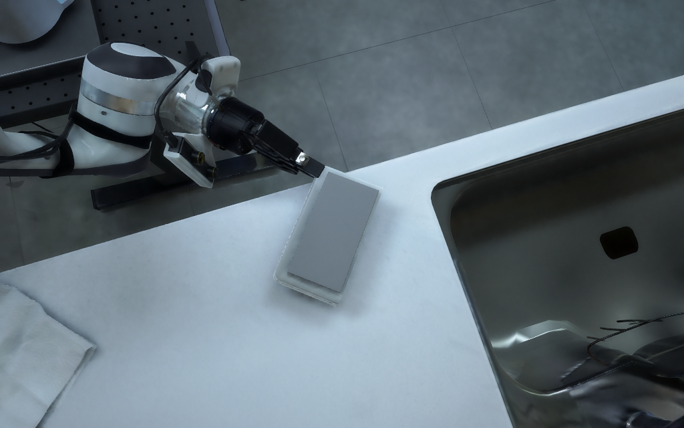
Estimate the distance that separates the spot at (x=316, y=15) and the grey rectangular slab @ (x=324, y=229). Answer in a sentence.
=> That's roughly 136.9 centimetres.
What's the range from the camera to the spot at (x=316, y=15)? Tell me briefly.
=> Roughly 163.7 centimetres from the viewpoint.
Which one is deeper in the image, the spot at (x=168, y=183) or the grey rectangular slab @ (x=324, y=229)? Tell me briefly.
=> Looks like the spot at (x=168, y=183).
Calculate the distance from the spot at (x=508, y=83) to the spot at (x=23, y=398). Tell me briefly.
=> About 173.2 centimetres apart.
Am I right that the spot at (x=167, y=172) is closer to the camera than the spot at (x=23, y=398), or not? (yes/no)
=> no
